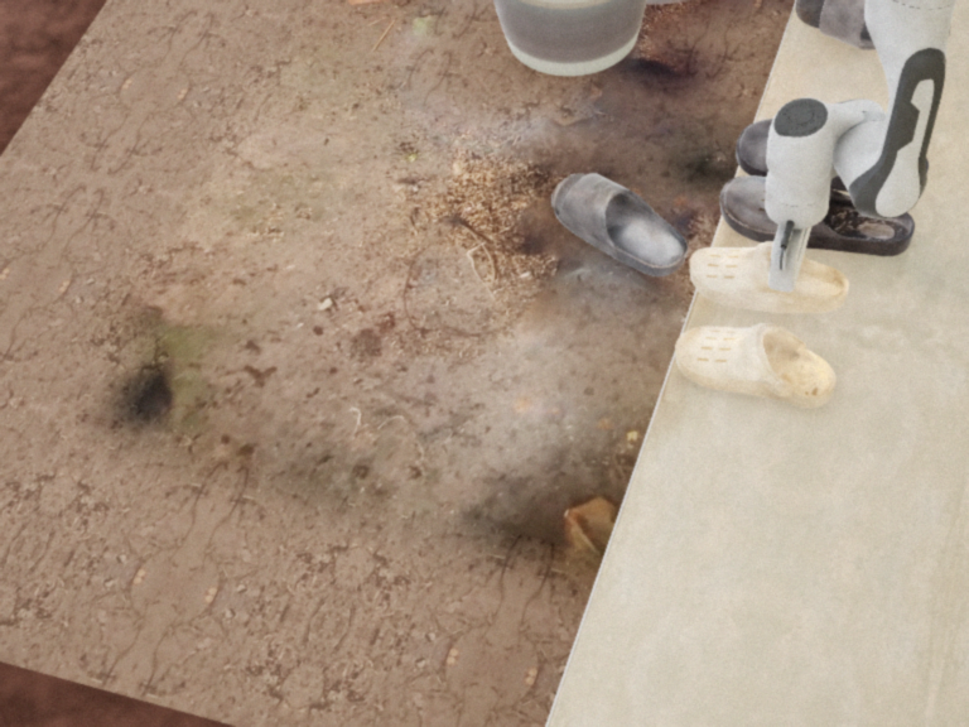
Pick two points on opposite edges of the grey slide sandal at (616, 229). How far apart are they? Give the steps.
True size ≈ 10.8 cm
Opposite edges: (604, 251), (637, 194)
Size in pixels = √((637 - 604)² + (251 - 194)²) = 66 px
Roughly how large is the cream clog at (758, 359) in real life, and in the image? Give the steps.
True size ≈ 22.7 cm
Opposite edges: (676, 342), (835, 375)
Size in pixels = √((835 - 676)² + (375 - 342)²) = 162 px
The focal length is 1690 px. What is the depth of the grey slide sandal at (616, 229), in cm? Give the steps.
Depth = focal length × true size / size in pixels = 1690 × 10.8 / 66 = 276.5 cm
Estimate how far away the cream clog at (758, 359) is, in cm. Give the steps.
Depth = focal length × true size / size in pixels = 1690 × 22.7 / 162 = 236.8 cm
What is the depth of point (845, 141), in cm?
225.5
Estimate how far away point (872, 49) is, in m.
2.813
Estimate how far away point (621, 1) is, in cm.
290.4
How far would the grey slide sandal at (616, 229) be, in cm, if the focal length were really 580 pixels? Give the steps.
Depth = focal length × true size / size in pixels = 580 × 10.8 / 66 = 94.9 cm
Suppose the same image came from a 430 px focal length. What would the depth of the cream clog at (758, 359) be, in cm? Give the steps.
Depth = focal length × true size / size in pixels = 430 × 22.7 / 162 = 60.3 cm
